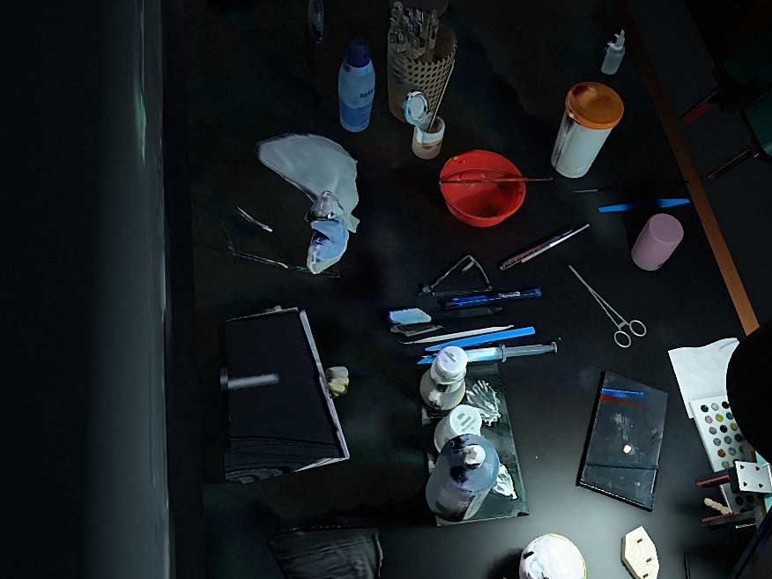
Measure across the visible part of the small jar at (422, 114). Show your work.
True span ≈ 10.0 cm
Opposite edges: (417, 88), (432, 157)
Span in the image = sqrt((432 - 417)^2 + (157 - 88)^2) = 71 px
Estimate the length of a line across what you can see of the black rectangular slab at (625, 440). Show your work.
True span ≈ 8.4 cm
Opposite edges: (590, 432), (660, 449)
Span in the image = sqrt((660 - 590)^2 + (449 - 432)^2) = 72 px
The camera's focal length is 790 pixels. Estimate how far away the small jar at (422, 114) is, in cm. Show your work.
Distance from the camera = focal length * true span / span in the image = 790 * 10.0 / 71 = 111.3 cm
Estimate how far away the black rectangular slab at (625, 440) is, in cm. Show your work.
Distance from the camera = focal length * true span / span in the image = 790 * 8.4 / 72 = 92.2 cm
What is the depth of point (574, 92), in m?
1.027
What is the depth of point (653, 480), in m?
0.894
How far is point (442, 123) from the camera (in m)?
1.074
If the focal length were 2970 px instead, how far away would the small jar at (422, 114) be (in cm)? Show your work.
Distance from the camera = focal length * true span / span in the image = 2970 * 10.0 / 71 = 418.3 cm
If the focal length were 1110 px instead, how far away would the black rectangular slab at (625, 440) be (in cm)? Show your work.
Distance from the camera = focal length * true span / span in the image = 1110 * 8.4 / 72 = 129.5 cm
